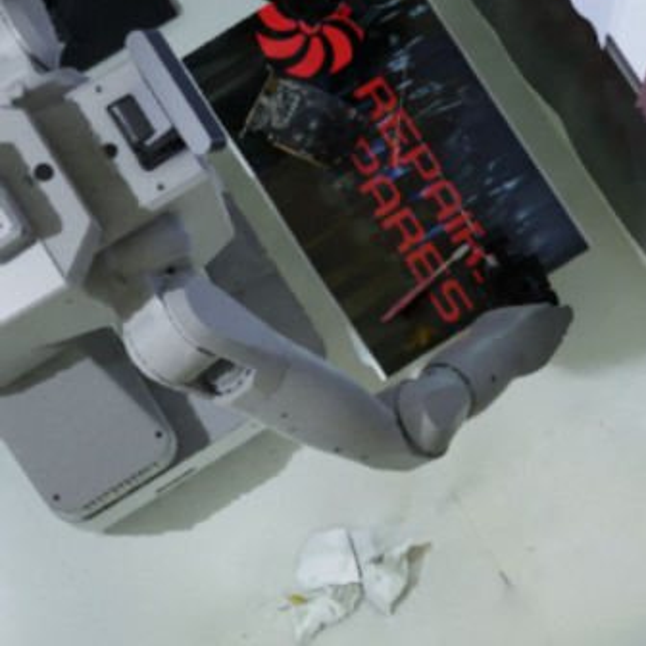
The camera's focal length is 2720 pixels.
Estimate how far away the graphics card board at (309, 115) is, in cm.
437.6
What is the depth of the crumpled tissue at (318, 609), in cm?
441.1
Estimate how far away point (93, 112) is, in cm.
338.4
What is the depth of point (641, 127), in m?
3.922
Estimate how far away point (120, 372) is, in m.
4.125
